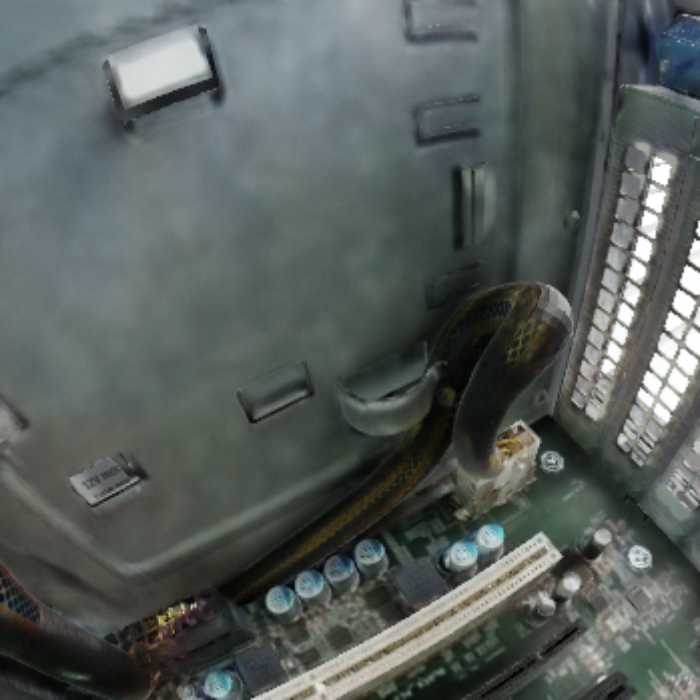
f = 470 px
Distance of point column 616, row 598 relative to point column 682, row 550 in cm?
2.9 centimeters.
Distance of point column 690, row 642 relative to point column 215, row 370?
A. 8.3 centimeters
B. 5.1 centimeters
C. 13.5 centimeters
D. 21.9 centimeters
C
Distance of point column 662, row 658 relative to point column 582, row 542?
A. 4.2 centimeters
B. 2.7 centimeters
A
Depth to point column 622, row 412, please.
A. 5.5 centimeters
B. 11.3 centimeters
B
